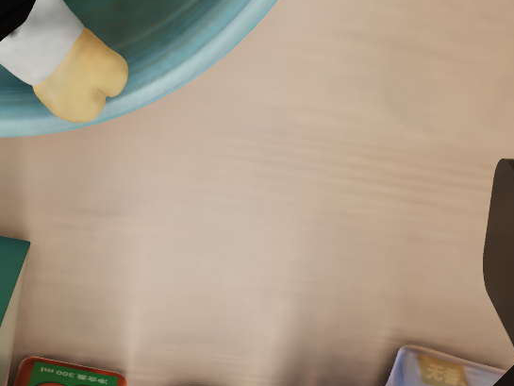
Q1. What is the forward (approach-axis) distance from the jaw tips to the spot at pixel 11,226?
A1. around 280 mm

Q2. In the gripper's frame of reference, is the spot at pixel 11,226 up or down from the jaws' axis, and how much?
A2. 148 mm down

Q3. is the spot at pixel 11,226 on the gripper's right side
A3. no

